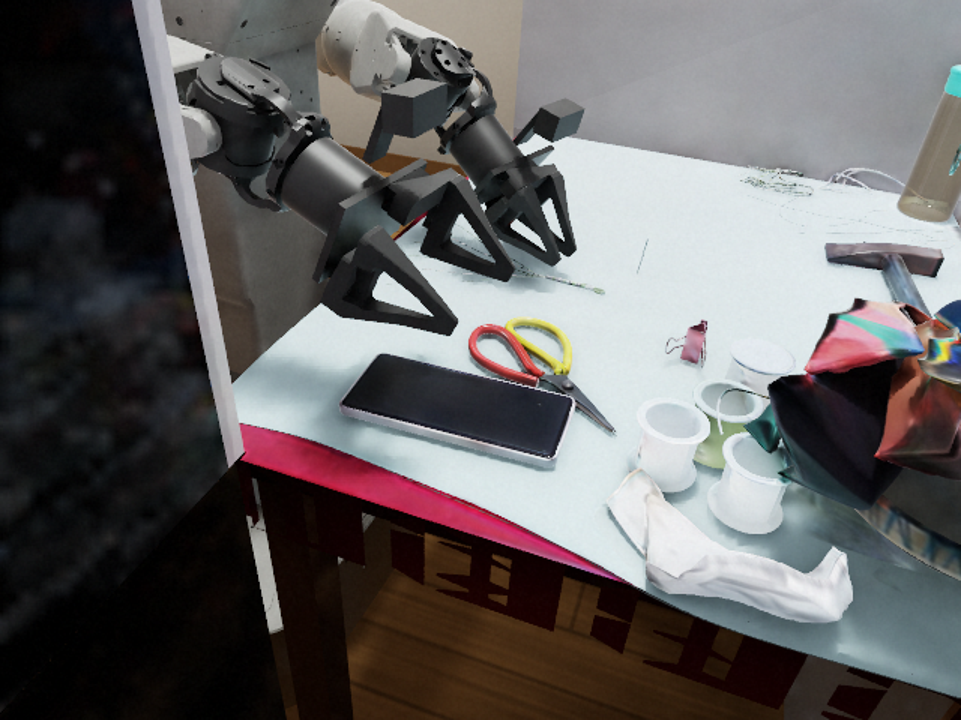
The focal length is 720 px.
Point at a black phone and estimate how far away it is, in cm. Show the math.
Location: (544, 414)
Edges: (356, 379), (565, 434)
Apparent size = sqrt((565 - 356)**2 + (434 - 379)**2) = 216 px
Real size ~ 16.6 cm
Depth = focal length * real size / apparent size = 720 * 16.6 / 216 = 55.3 cm
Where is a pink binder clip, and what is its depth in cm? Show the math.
Location: (692, 347)
Edges: (683, 359), (698, 324)
Apparent size = sqrt((698 - 683)**2 + (359 - 324)**2) = 38 px
Real size ~ 3.4 cm
Depth = focal length * real size / apparent size = 720 * 3.4 / 38 = 64.4 cm
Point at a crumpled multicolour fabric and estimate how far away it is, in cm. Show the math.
Location: (864, 428)
Edges: (838, 312), (838, 502)
Apparent size = 502 - 312 = 190 px
Real size ~ 11.0 cm
Depth = focal length * real size / apparent size = 720 * 11.0 / 190 = 41.7 cm
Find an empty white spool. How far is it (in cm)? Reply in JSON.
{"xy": [665, 432], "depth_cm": 51.4}
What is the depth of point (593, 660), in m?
1.198
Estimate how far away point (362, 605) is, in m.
1.171
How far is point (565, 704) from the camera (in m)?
1.134
